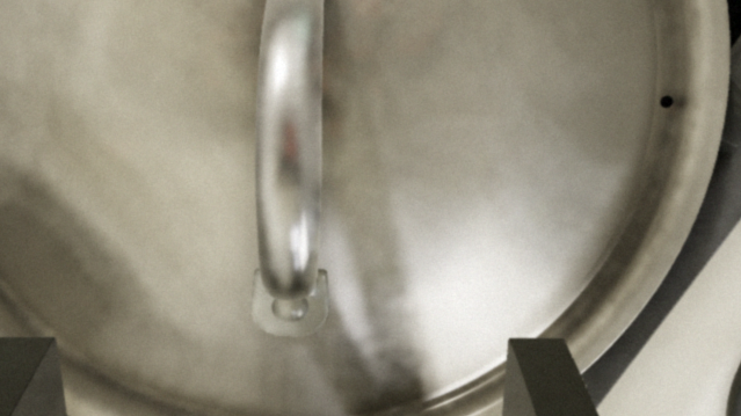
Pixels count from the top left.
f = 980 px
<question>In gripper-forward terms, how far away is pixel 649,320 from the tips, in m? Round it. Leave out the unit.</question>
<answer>0.12</answer>
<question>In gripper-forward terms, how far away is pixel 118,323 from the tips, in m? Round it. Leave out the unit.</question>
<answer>0.11</answer>
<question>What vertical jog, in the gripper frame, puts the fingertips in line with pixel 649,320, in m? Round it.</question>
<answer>down by 0.05</answer>
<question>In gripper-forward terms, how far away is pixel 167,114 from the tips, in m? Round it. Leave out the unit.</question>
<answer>0.10</answer>
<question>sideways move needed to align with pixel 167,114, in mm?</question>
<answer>left by 29</answer>
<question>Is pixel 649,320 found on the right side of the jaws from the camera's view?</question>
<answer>Yes.</answer>
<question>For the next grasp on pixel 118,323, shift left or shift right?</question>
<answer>left</answer>
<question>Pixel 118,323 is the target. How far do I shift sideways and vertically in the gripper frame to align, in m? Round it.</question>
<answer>left by 0.05; down by 0.05</answer>
